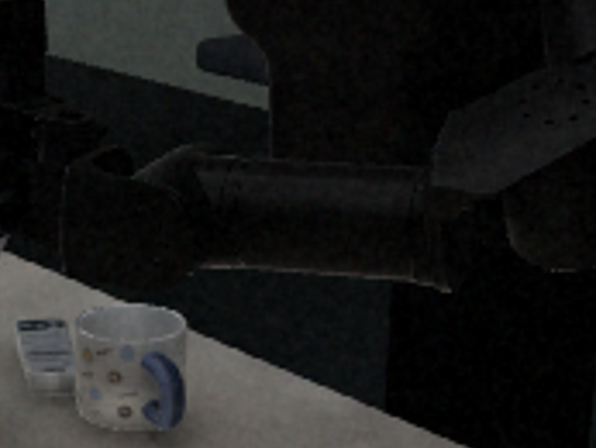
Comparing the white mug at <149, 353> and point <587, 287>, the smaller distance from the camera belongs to the white mug at <149, 353>.
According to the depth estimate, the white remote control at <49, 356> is 1.44 m from the camera.
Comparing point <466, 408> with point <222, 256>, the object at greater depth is point <466, 408>.
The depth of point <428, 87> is 1.43 m.
